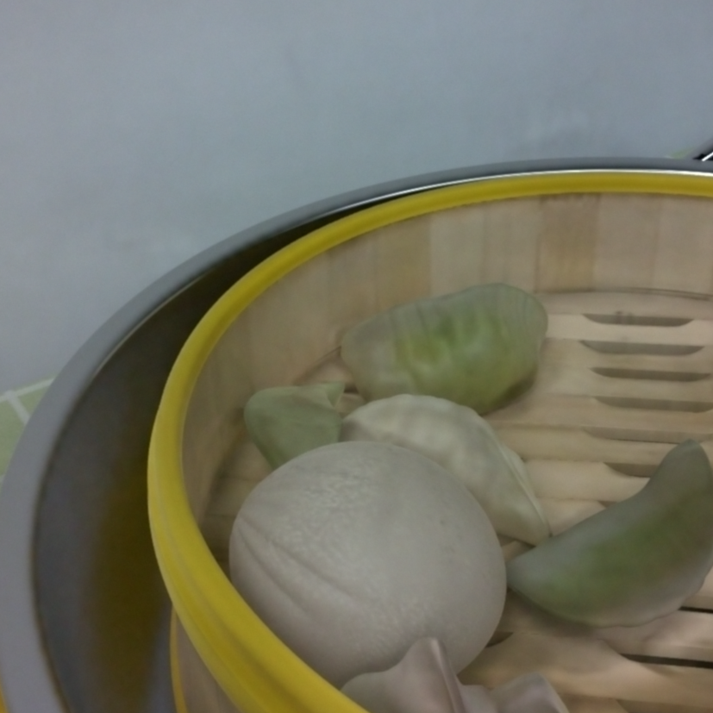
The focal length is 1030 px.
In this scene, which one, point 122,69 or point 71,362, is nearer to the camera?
point 71,362

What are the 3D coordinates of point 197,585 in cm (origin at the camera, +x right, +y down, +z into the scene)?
(-2.5, 3.6, 16.3)

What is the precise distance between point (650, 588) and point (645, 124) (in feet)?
1.210

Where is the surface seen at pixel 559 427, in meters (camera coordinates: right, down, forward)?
(0.051, 0.018, 0.259)

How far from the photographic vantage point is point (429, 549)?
0.558 feet

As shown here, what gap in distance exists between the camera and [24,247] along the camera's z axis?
0.350m

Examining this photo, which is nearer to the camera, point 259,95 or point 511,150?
point 259,95

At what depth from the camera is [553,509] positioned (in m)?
0.234

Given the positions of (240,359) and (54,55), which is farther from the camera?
(54,55)

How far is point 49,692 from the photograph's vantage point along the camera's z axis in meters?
0.158

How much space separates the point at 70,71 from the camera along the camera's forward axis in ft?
1.093

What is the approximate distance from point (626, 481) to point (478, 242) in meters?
0.090

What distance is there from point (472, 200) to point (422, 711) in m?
0.174

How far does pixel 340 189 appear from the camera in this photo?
0.417 m

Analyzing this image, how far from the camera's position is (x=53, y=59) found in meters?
0.328

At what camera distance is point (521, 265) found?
1.009ft

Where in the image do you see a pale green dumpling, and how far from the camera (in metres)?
(457, 339), 0.255 metres

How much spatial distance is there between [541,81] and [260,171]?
14.5 centimetres
